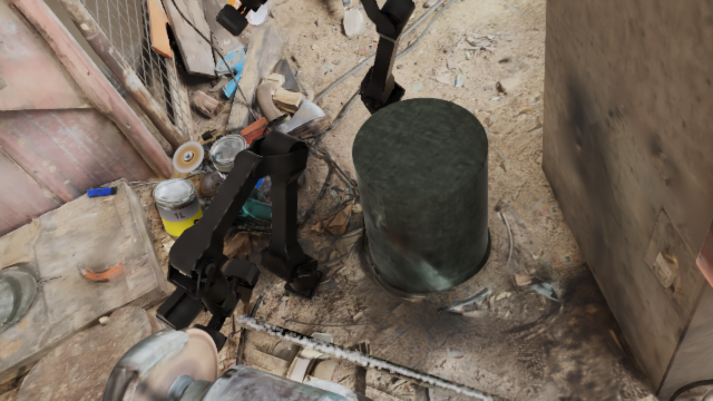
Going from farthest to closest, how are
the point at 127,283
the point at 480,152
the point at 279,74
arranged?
the point at 279,74, the point at 127,283, the point at 480,152

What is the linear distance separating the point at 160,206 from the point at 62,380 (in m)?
0.434

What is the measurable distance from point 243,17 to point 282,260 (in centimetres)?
55.2

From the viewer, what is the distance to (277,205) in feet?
4.211

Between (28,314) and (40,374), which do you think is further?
(28,314)

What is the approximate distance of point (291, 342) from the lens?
4.482 feet

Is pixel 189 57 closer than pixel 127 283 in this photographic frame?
No

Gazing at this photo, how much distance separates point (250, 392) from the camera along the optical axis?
83.3 cm

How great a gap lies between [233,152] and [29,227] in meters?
0.541

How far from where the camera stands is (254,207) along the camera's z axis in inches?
62.25

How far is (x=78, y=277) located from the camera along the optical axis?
1541 millimetres

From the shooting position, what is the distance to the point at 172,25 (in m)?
1.906

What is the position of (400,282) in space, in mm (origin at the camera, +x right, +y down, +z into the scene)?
(92, 170, 1428)

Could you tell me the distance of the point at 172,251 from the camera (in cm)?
112.6

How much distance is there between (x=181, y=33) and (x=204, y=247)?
0.989m

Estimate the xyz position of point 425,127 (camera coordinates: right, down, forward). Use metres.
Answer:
(0.129, -0.138, 1.295)

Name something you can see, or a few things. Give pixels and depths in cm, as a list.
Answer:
- long metal strip (421, 375): 126.8 cm
- large dark green cylinder (417, 242): 130.5 cm

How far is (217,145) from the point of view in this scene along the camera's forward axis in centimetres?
162.6
